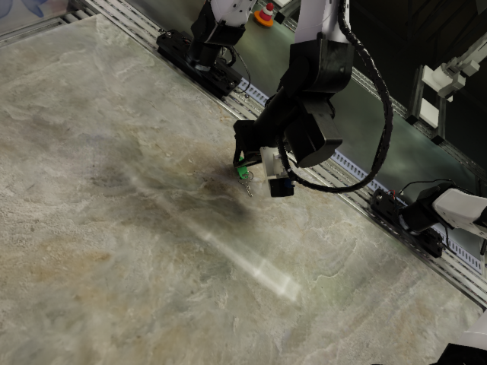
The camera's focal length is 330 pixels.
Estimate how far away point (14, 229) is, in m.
0.44
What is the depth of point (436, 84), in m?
1.27
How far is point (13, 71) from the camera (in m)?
0.56
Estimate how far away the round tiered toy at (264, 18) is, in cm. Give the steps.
Physical size ≈ 5.5 cm
Edge pixels: (264, 7), (264, 26)
Size in pixels = 26 - 7 = 19 px
Depth = focal length · physical size / size in pixels = 330 · 5.5 / 19 = 95.5 cm
